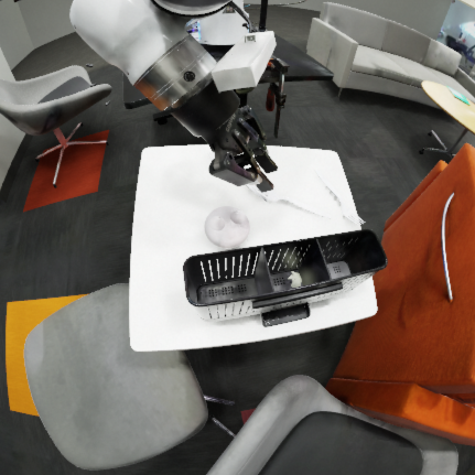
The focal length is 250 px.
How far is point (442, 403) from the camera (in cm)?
30.5
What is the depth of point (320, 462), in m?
0.410
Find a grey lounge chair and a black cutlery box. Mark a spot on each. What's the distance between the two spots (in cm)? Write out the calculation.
Grey lounge chair: at (54, 97), depth ≈ 118.0 cm
Black cutlery box: at (357, 255), depth ≈ 35.4 cm
Gap in the image plane ≈ 170.8 cm
Depth gap = 118.0 - 35.4 = 82.6 cm
Total distance = √(gap in the image plane² + depth gap²) = √(170.8² + 82.6²) = 189.7 cm
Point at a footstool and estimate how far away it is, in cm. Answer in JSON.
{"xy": [129, 421], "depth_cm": 47.3}
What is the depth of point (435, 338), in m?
0.354
